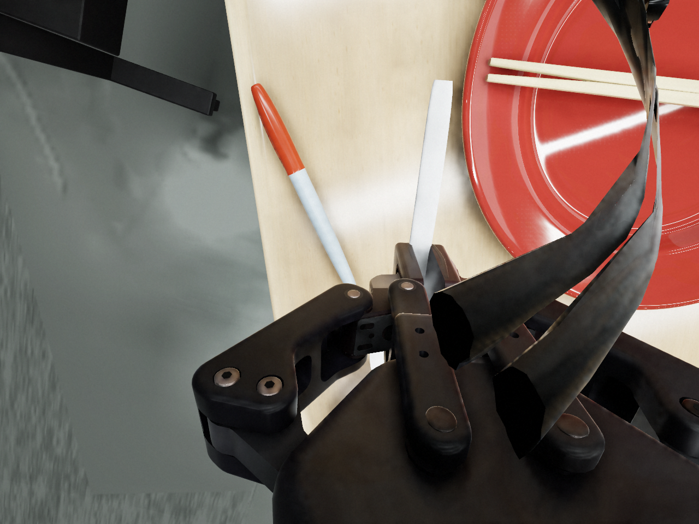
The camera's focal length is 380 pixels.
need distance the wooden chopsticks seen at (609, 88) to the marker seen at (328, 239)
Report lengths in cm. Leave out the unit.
17.7
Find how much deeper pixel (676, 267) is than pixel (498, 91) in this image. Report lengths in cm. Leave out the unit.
3.5
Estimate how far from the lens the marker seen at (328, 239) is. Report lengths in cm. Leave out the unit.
24.3
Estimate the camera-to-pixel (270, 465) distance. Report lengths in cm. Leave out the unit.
7.4
